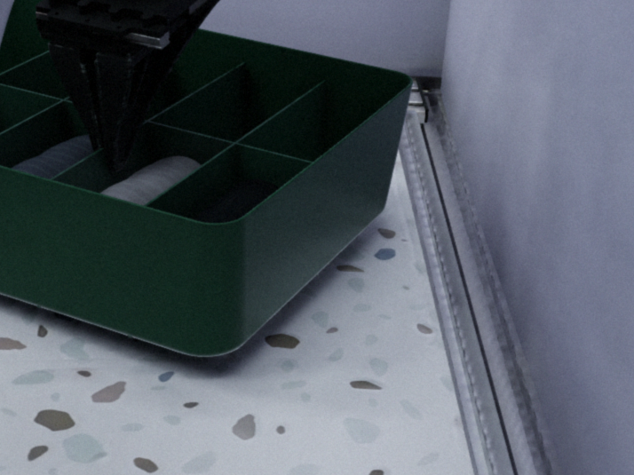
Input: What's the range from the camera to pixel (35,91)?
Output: 86.4 centimeters
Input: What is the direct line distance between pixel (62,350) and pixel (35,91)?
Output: 22.5 centimeters
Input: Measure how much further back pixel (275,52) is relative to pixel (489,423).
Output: 14.5 centimeters
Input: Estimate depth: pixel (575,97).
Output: 69.6 centimeters
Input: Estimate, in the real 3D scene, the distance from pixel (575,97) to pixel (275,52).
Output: 23.0 centimeters
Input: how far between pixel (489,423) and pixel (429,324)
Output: 7.6 centimeters
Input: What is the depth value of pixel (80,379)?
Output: 68.8 centimeters
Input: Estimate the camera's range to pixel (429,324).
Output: 75.4 centimeters
